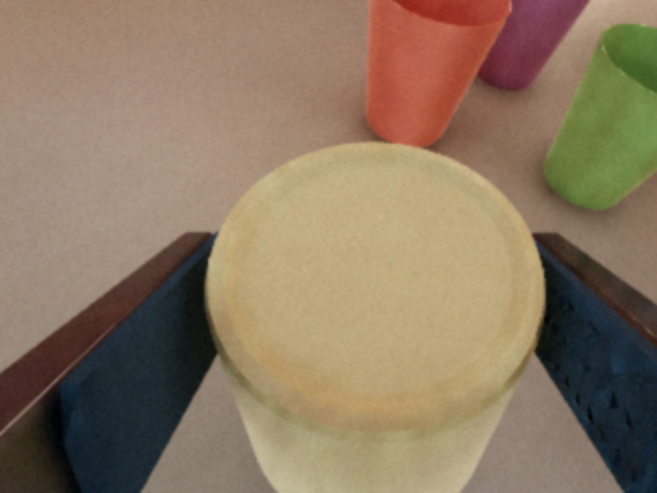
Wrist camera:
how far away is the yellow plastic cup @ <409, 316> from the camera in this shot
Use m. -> About 0.064 m.
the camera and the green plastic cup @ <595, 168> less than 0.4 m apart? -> Yes
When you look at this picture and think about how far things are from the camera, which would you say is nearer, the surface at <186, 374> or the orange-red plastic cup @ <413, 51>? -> The surface at <186, 374>, it seems.
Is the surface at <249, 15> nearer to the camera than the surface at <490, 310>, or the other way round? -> The surface at <490, 310> is closer to the camera.
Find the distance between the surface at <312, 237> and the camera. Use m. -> Maybe 0.073 m.
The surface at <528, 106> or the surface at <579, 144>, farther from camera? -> The farther one is the surface at <528, 106>.
